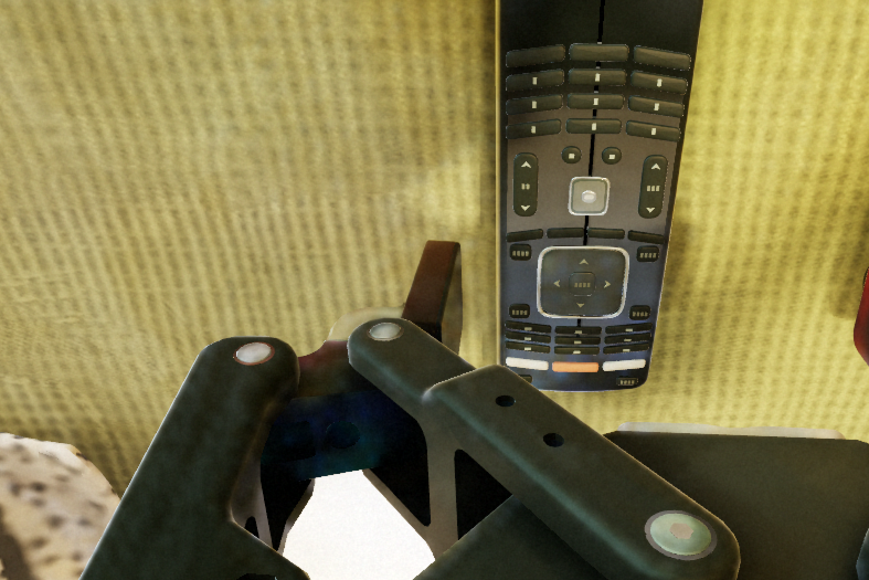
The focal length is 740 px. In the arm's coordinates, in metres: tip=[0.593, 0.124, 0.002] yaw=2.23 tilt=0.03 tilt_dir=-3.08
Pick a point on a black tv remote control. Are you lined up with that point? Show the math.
Black tv remote control: pixel (584, 203)
Where the gripper would land: (630, 195)
Error right in the picture ≈ -0.013 m
Error up in the picture ≈ -0.002 m
Picture right, in the arm's axes = (cos(yaw), sin(yaw)) = (cos(2.23), sin(2.23)) = (-0.612, 0.790)
Picture up, in the arm's axes = (-sin(yaw), cos(yaw)) = (-0.790, -0.612)
Move = error right × picture right + error up × picture up = -0.013 × (-0.612, 0.790) + (-0.002) × (-0.790, -0.612) = (0.010, -0.009) m
Goal = tip + move = (0.593, 0.124) + (0.010, -0.009) = (0.603, 0.115) m
Distance to move = √(0.010² + (-0.009)²) = 0.013 m
Lined up (within 0.02 m)? 0.013 < 0.02, so yes
